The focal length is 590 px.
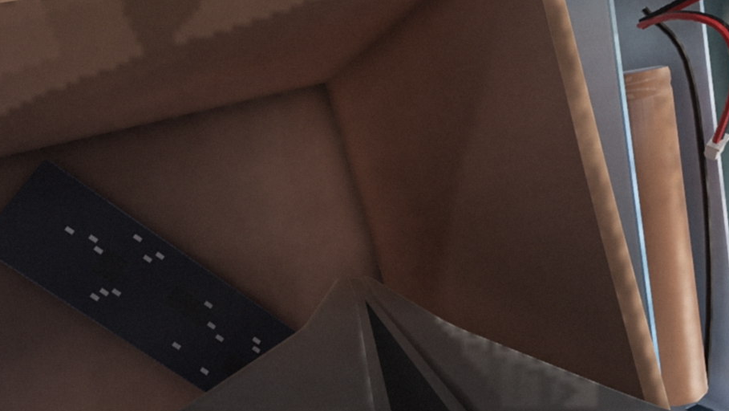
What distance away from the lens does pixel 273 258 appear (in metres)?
0.125

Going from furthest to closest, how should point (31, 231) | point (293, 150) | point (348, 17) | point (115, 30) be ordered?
point (293, 150) → point (31, 231) → point (348, 17) → point (115, 30)

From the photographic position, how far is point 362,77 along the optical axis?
0.113 meters

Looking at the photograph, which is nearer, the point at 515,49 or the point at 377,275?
the point at 515,49

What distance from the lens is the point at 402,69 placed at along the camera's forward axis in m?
0.099

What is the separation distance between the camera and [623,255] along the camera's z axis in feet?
0.220

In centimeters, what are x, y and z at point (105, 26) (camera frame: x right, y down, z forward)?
(-2.7, -1.8, 5.8)

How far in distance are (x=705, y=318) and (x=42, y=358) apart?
14.3 cm

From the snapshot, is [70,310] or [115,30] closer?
[115,30]

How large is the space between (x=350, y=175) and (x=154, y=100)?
0.160ft

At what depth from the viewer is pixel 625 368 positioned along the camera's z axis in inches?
2.78

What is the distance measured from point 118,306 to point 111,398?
18mm

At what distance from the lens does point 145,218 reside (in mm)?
115

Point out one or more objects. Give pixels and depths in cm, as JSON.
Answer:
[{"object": "circuit board", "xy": [85, 270], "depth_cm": 10.9}]

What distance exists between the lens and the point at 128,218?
11.2cm

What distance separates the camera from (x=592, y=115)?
6.7 centimetres

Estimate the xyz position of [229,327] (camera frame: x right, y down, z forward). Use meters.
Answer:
(-0.027, 0.025, 0.119)

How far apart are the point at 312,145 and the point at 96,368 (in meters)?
0.063
